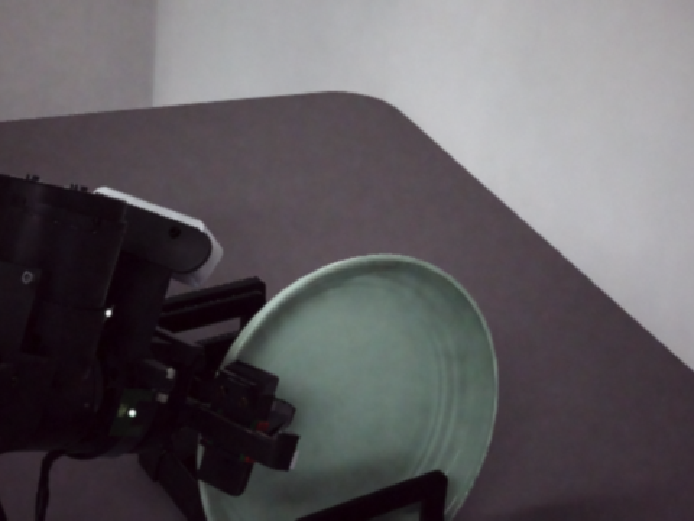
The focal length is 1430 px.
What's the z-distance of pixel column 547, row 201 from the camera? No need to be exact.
4 feet
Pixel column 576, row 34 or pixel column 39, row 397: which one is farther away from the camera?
pixel column 576, row 34
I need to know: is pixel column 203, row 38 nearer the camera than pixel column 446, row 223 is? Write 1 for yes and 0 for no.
0
